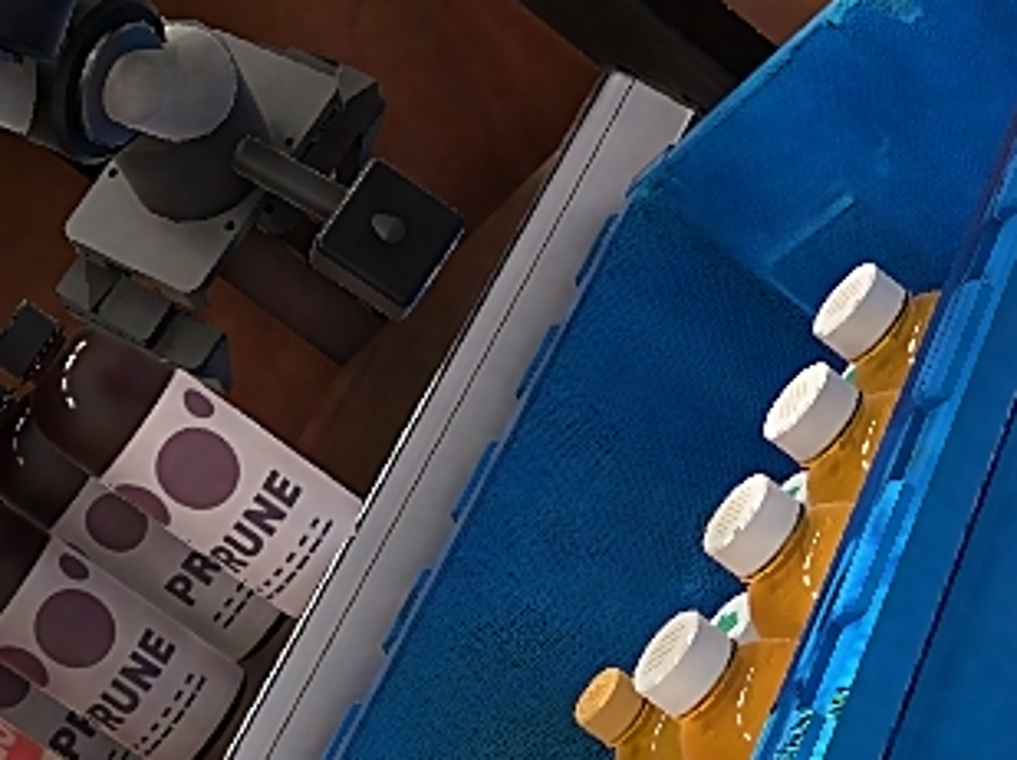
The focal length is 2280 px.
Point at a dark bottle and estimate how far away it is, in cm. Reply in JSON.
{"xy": [232, 462], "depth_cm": 104.5}
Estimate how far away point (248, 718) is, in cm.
100.7
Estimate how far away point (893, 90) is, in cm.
104.0
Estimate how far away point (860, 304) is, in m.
1.007
